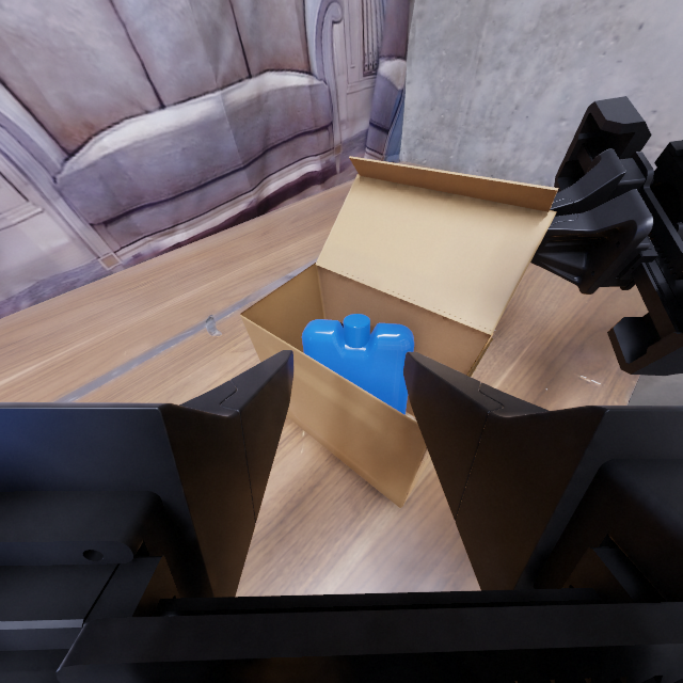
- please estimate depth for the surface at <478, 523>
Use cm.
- ~6.6 centimetres
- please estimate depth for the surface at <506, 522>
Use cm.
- ~5.7 centimetres
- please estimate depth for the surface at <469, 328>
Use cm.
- ~18.7 centimetres
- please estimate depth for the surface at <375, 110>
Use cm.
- ~73.4 centimetres
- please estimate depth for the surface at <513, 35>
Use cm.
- ~59.4 centimetres
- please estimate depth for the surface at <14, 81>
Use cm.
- ~35.5 centimetres
